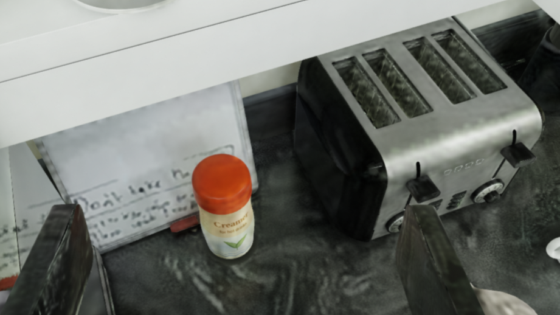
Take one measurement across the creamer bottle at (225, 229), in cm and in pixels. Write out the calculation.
True size ≈ 7.1 cm
Edge pixels: (203, 233), (254, 226)
Apparent size = √((254 − 203)² + (233 − 226)²) = 51 px
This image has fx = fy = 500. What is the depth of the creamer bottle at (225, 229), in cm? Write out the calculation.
Distance = focal length × true size ÷ apparent size = 500 × 7.1 ÷ 51 = 69.6 cm
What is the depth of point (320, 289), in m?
0.705
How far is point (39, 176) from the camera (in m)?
0.523
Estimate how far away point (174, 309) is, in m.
0.696
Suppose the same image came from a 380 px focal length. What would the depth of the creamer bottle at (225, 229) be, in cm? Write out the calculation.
Distance = focal length × true size ÷ apparent size = 380 × 7.1 ÷ 51 = 52.9 cm
